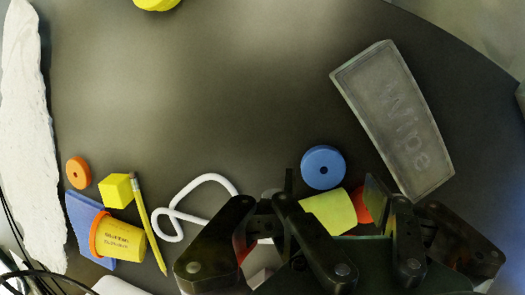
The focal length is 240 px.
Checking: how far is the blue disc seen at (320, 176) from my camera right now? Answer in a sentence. It's roughly 194 mm from the lens.
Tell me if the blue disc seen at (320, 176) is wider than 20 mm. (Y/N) Y
